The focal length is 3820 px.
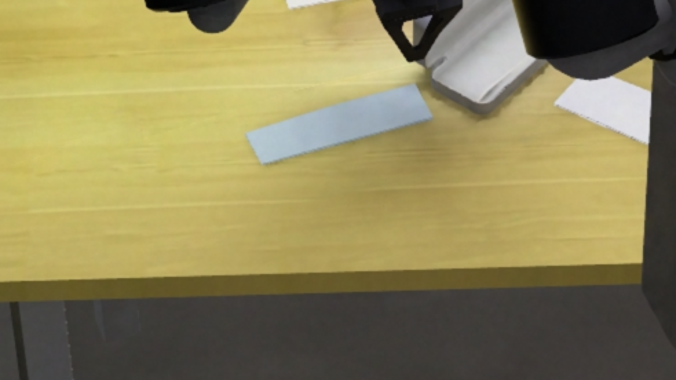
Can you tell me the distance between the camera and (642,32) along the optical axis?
262.5cm

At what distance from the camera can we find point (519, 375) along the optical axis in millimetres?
3978

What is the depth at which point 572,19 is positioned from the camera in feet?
8.56

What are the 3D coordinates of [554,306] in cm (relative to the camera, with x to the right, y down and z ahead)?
(22.8, 12.3, 404.2)

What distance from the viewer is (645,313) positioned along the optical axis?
403.3cm

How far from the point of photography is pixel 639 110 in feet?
10.50

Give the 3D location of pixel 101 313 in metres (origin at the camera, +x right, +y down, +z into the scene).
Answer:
(-0.248, 0.129, 3.992)

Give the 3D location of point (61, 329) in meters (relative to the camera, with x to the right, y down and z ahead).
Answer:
(-0.231, 0.117, 3.186)

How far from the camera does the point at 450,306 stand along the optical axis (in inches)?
159.29

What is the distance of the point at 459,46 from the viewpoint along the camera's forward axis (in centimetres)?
323.4

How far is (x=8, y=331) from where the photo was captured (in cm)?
403.7

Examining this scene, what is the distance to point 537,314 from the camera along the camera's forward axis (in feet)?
13.24
